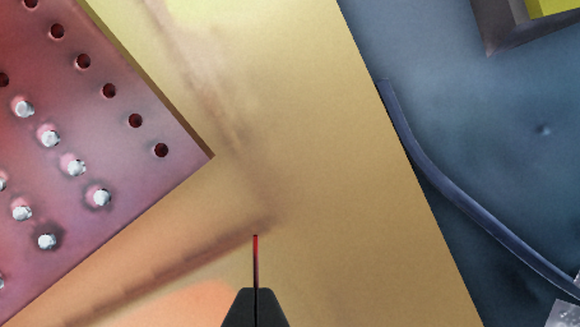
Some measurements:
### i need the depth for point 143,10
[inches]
~8.0 inches.

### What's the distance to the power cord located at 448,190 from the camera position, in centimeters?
~21.9 centimeters.

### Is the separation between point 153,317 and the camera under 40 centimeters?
Yes.

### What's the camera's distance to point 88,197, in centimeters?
~17.6 centimeters.

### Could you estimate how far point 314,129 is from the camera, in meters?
~0.212 meters.

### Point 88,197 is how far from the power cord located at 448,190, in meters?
~0.157 meters.

